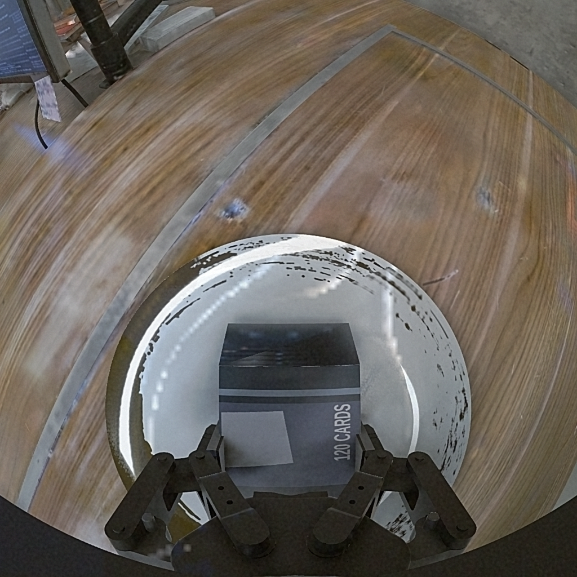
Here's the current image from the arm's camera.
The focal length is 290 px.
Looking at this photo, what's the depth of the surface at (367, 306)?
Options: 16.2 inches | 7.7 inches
7.7 inches
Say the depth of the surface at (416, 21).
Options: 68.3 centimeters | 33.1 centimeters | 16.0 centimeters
33.1 centimeters
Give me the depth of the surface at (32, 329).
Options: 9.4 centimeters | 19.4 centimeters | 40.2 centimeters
19.4 centimeters
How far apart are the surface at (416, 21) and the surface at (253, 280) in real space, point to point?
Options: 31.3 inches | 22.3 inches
22.3 inches
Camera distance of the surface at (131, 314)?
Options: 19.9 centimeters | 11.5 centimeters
19.9 centimeters
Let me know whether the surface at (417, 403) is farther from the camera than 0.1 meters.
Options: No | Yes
Yes
